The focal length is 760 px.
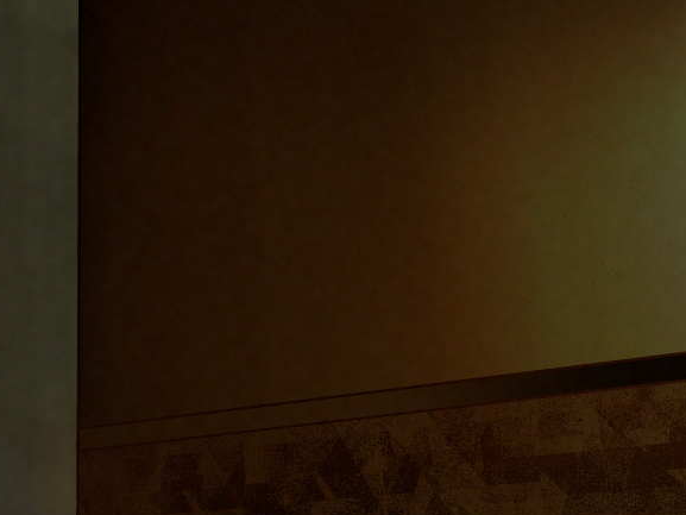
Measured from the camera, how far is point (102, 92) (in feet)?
2.088

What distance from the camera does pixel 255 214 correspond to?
56.5 cm

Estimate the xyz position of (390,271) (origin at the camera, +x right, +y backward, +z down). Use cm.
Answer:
(3.3, -52.1, 1.0)

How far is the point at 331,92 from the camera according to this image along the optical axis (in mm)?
567

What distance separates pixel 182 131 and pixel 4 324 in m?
0.195

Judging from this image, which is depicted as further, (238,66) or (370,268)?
(238,66)

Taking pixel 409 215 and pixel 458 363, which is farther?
pixel 409 215

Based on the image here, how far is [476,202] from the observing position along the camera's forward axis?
0.512m

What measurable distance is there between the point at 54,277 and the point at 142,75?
0.590 feet

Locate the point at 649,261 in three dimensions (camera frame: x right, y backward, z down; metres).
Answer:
(0.193, -0.468, 0.002)

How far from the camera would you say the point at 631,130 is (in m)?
0.489

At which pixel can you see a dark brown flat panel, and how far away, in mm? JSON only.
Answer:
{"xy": [296, 74], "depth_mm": 580}

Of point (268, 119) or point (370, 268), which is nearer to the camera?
point (370, 268)

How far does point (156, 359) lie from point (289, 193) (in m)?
0.157

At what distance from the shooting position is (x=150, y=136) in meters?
0.611

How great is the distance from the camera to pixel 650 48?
1.629ft

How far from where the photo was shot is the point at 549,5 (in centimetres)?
52.6

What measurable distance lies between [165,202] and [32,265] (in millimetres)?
106
